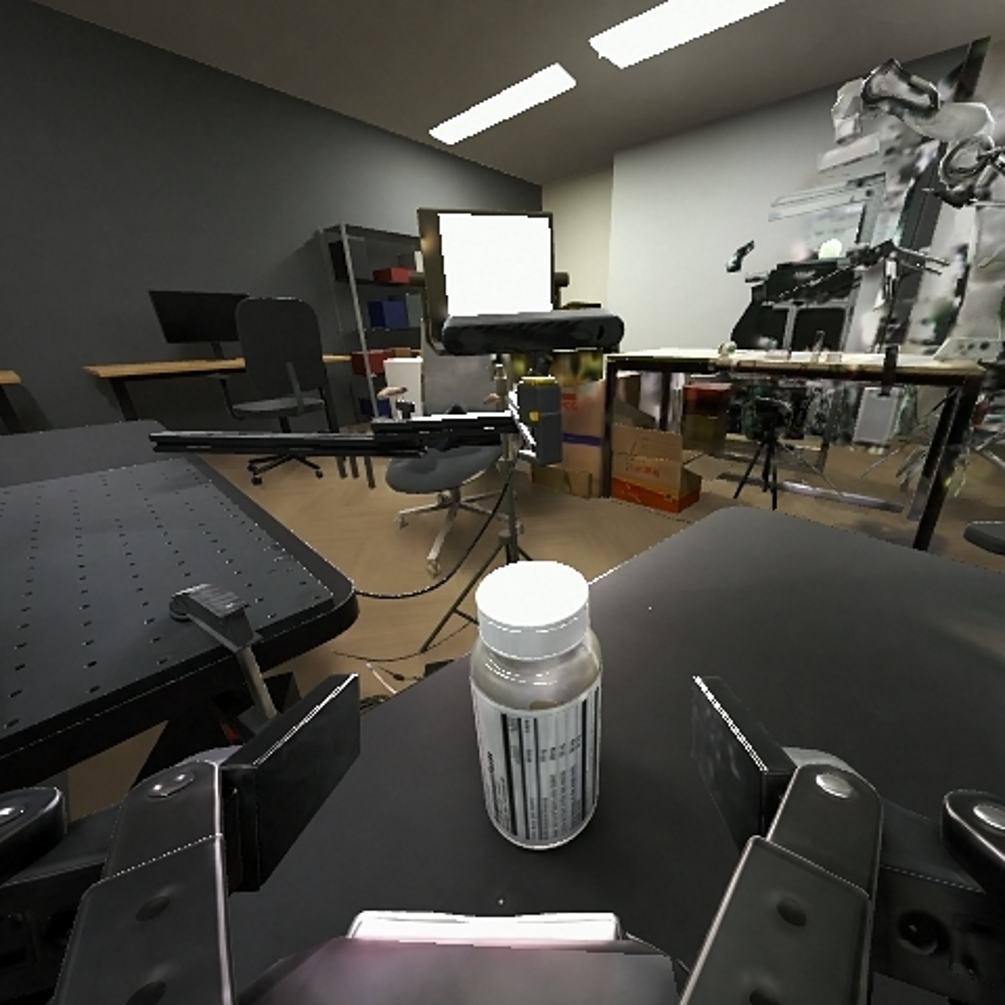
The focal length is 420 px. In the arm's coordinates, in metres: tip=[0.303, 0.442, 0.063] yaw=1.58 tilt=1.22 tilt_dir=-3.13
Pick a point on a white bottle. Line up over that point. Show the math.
White bottle: at (526, 704)
Where the gripper would land: (539, 883)
Gap right in the picture ≈ -0.002 m
Gap up in the picture ≈ 0.010 m
Picture right, in the arm's axes = (cos(yaw), sin(yaw)) = (cos(1.58), sin(1.58)) = (-0.009, 1.000)
Picture up, in the arm's axes = (-sin(yaw), cos(yaw)) = (-1.000, -0.009)
Move = gap right × picture right + gap up × picture up = -0.002 × (-0.009, 1.000) + 0.010 × (-1.000, -0.009) = (-0.010, -0.002) m
Goal = tip + move = (0.303, 0.442) + (-0.010, -0.002) = (0.293, 0.440) m
Distance to move = √((-0.010)² + (-0.002)²) = 0.010 m
Lined up already (within 0.02 m)? 0.010 < 0.02, so yes
